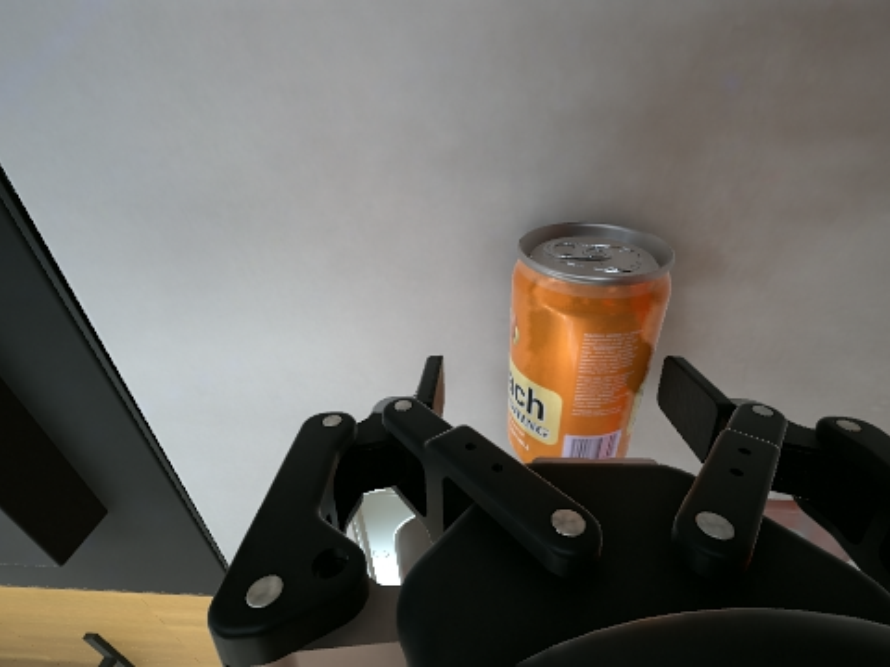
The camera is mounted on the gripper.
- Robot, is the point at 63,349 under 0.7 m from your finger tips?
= yep
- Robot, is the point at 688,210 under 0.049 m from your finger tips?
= nope
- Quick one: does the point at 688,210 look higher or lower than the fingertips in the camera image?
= higher
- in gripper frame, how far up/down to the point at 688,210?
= 0.061 m up
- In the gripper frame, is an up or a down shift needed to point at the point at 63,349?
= down
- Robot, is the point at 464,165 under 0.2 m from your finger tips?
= yep
